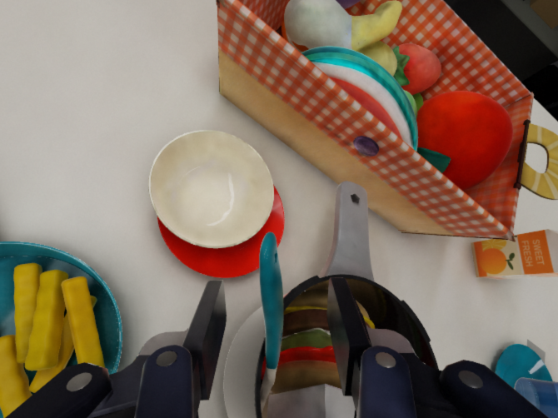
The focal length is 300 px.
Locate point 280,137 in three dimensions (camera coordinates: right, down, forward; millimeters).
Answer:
(1, -65, 279)

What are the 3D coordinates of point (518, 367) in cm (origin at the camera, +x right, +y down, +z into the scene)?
(25.5, 16.9, 31.8)

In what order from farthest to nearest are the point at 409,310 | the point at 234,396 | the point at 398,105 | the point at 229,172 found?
the point at 229,172 → the point at 398,105 → the point at 409,310 → the point at 234,396

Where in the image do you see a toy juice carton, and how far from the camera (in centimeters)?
(525, 263), 29.3 centimeters

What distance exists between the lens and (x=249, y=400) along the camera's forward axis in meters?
0.137

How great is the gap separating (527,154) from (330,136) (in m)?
0.405

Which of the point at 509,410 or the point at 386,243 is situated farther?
the point at 386,243

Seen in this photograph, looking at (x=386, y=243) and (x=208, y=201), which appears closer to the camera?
(x=208, y=201)

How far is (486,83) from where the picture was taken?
30.4 centimetres

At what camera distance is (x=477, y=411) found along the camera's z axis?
0.064 metres

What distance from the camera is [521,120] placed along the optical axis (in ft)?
0.932

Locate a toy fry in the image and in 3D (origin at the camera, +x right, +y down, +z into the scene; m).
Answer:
(77,309), at (-0.109, 0.054, 0.162)

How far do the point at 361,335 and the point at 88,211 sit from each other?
0.194 metres

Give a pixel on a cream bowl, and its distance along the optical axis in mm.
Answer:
[218,176], 236 mm

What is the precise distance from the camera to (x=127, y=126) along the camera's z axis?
0.230 metres

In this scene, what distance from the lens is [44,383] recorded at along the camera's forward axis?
0.156m

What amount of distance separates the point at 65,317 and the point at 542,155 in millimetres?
632

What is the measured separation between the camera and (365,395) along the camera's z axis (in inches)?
2.64

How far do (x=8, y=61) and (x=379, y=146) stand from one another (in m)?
0.262

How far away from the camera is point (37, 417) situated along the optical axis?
0.062 metres
